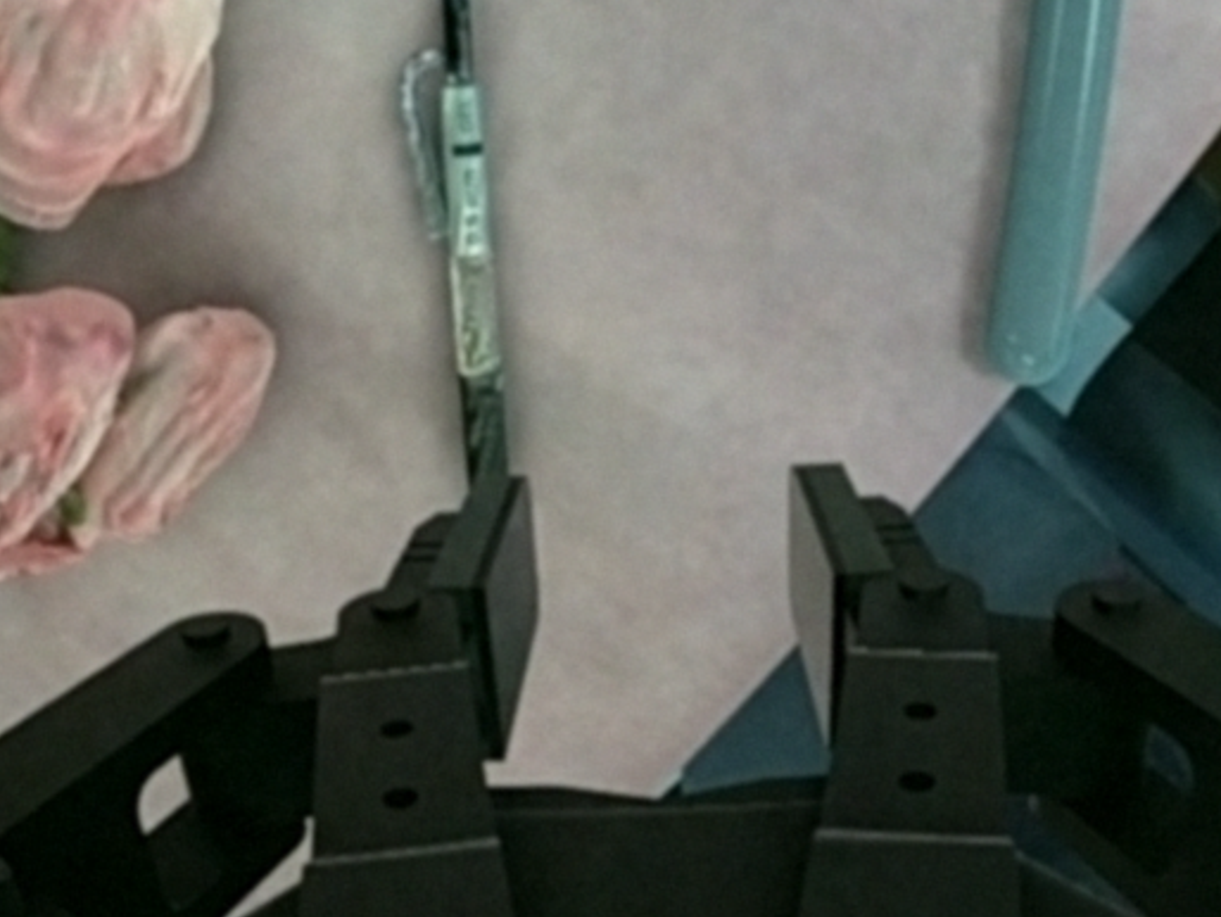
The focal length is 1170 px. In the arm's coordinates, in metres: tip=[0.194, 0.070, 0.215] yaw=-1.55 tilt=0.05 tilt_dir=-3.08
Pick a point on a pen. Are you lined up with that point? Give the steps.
Pen: at (469, 150)
Going straight down, the gripper lands at: (657, 310)
Error right in the picture ≈ -0.038 m
Error up in the picture ≈ 0.040 m
Picture right, in the arm's axes = (cos(yaw), sin(yaw)) = (cos(-1.55), sin(-1.55)) = (0.021, -1.000)
Picture up, in the arm's axes = (-sin(yaw), cos(yaw)) = (1.000, 0.021)
Move = error right × picture right + error up × picture up = -0.038 × (0.021, -1.000) + 0.040 × (1.000, 0.021) = (0.039, 0.039) m
New position = tip + move = (0.194, 0.070) + (0.039, 0.039) = (0.233, 0.109) m
Length of the move = √(0.039² + 0.039²) = 0.055 m
Lined up (within 0.02 m)? 0.055 ≥ 0.02, so no
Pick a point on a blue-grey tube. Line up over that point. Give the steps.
Blue-grey tube: at (1048, 279)
Going straight down, the gripper lands at: (657, 310)
Error right in the picture ≈ 0.086 m
Error up in the picture ≈ 0.009 m
Picture right, in the arm's axes = (cos(yaw), sin(yaw)) = (cos(-1.55), sin(-1.55)) = (0.021, -1.000)
Picture up, in the arm's axes = (-sin(yaw), cos(yaw)) = (1.000, 0.021)
Move = error right × picture right + error up × picture up = 0.086 × (0.021, -1.000) + 0.009 × (1.000, 0.021) = (0.011, -0.086) m
New position = tip + move = (0.194, 0.070) + (0.011, -0.086) = (0.205, -0.016) m
Length of the move = √(0.011² + (-0.086)²) = 0.087 m
Lined up already (within 0.02 m)? 0.087 ≥ 0.02, so no
